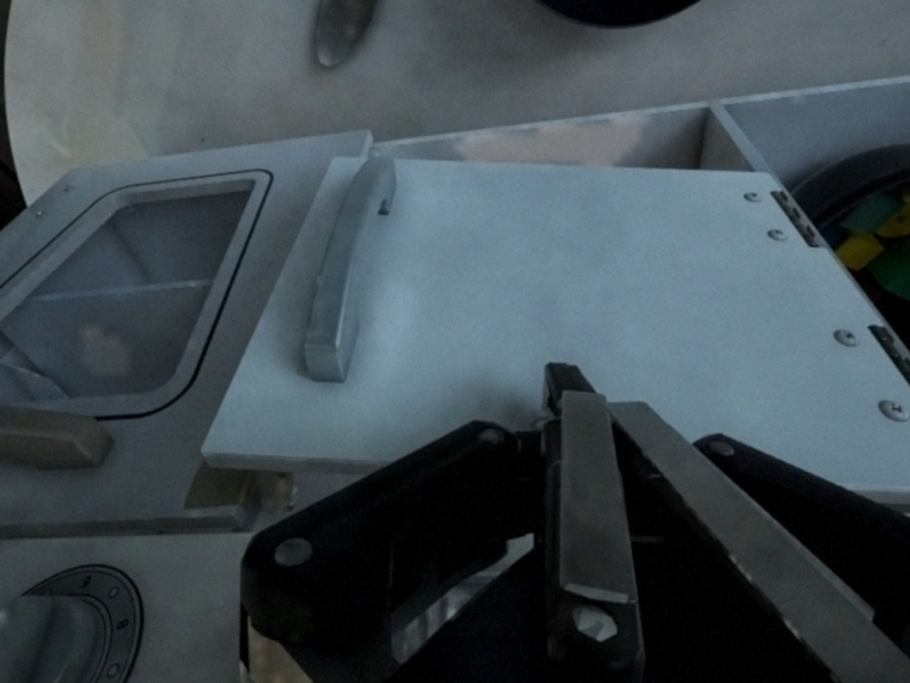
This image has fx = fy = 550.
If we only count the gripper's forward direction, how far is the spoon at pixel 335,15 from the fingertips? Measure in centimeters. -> 29.3 centimeters.
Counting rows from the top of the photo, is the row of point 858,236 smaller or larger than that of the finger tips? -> Smaller.
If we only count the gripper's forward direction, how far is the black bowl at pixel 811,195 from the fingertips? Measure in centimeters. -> 21.9 centimeters.
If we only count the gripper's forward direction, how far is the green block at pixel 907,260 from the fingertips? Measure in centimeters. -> 24.2 centimeters.
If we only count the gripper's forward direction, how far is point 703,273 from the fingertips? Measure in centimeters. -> 7.2 centimeters.
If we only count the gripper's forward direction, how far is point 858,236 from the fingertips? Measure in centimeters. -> 25.8 centimeters.
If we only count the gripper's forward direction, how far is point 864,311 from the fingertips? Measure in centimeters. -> 5.3 centimeters.
